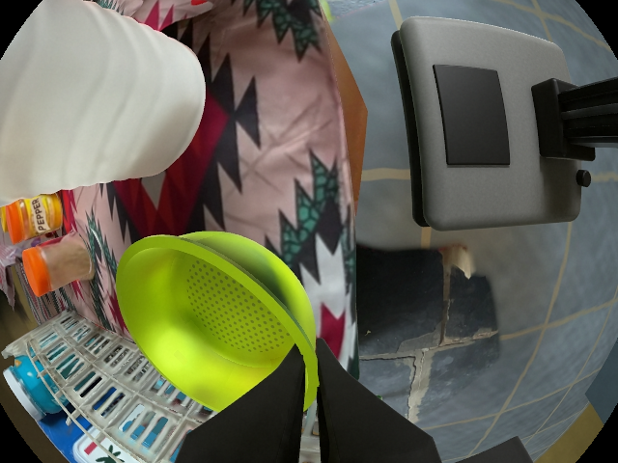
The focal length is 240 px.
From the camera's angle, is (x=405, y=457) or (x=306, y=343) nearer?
(x=405, y=457)

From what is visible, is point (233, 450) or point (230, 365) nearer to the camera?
point (233, 450)

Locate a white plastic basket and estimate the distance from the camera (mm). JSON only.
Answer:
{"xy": [130, 376], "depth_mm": 162}

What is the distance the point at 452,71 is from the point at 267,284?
1.622ft

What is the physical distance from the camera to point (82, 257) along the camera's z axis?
0.18 meters

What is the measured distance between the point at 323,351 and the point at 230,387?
0.09m

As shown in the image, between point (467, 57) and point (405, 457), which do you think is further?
point (467, 57)

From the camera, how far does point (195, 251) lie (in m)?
0.08

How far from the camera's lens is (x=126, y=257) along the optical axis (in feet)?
0.29

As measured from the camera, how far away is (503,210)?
1.263 ft

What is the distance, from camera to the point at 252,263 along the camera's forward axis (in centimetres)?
9.0

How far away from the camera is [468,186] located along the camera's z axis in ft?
1.28

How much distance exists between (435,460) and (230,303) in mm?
131

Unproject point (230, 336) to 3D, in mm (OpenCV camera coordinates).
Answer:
(-52, 69, 145)

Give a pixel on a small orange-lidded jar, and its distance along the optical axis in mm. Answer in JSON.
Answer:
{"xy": [66, 257], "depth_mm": 156}

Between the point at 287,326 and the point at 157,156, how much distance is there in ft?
0.35

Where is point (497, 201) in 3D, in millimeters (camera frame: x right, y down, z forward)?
(379, -61, 384)

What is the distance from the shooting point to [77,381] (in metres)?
0.13

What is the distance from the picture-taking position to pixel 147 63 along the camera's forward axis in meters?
0.07
